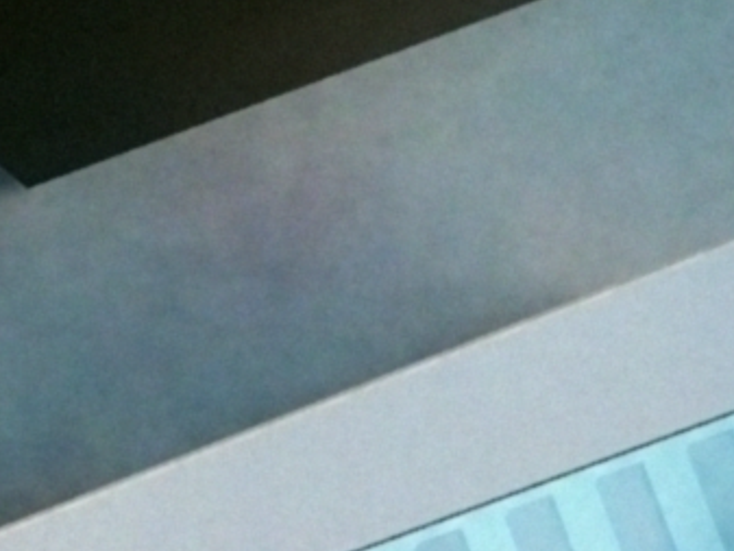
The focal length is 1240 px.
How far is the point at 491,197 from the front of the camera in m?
0.798

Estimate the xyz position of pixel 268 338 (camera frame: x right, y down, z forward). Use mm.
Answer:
(-61, 39, 775)

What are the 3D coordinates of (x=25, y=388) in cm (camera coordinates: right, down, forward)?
(-21.4, 7.0, 75.7)

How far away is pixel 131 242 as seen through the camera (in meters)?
0.774

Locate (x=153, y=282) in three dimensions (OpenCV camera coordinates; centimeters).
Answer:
(-13.4, 0.4, 77.2)

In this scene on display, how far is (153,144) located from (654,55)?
1.048 ft

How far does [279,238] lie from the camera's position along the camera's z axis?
0.783 m

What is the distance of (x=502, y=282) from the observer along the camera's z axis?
792 mm

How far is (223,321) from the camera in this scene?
77.3cm

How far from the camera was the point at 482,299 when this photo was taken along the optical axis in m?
0.790

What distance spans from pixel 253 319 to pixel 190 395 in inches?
2.44

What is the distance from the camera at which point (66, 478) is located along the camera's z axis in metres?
0.753

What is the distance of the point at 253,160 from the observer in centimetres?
78.7

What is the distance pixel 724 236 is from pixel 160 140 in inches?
14.05

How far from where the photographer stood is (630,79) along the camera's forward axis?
2.671ft
